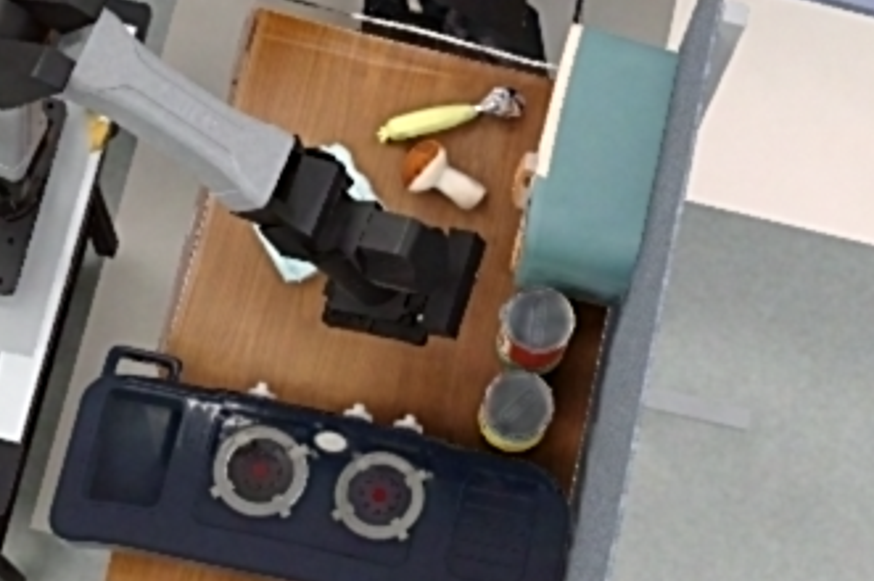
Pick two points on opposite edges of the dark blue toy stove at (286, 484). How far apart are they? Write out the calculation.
Real size ~ 46.0 cm
Opposite edges: (68, 440), (567, 541)
Size in the image = sqrt((567 - 68)**2 + (541 - 440)**2) = 509 px
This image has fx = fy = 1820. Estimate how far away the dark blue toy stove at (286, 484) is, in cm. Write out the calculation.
Depth = focal length * real size / size in the image = 1820 * 46.0 / 509 = 164.5 cm
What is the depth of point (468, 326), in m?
1.770
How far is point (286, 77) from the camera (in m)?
1.799
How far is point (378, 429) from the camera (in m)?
1.690
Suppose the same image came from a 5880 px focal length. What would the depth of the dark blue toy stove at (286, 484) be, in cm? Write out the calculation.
Depth = focal length * real size / size in the image = 5880 * 46.0 / 509 = 531.4 cm
